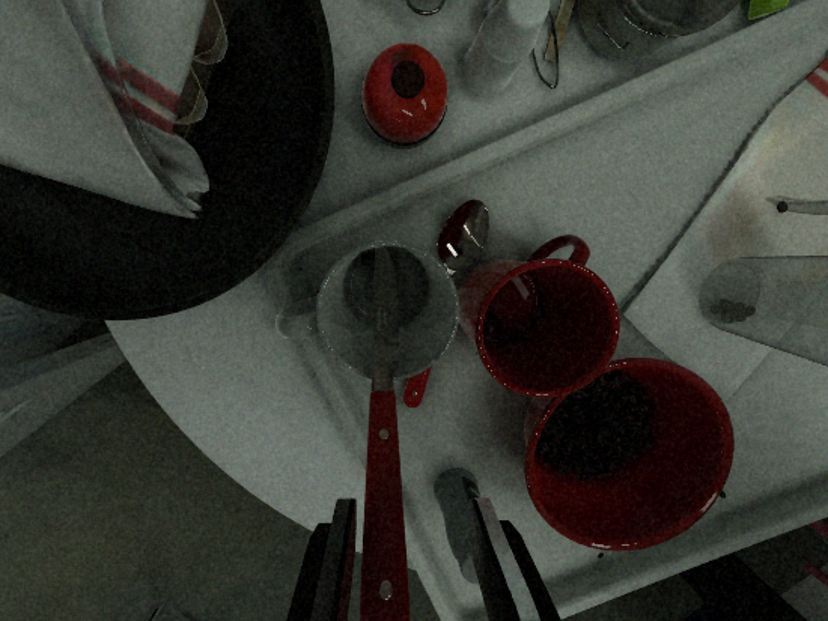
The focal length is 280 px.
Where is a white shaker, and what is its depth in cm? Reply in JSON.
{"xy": [508, 44], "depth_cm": 18.0}
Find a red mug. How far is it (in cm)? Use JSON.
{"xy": [556, 305], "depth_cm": 23.1}
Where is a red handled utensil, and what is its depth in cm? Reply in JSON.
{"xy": [384, 609], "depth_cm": 9.5}
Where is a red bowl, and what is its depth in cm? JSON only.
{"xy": [607, 518], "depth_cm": 24.4}
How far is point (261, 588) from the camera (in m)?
1.15
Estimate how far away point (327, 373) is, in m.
0.24
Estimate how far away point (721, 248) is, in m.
0.25
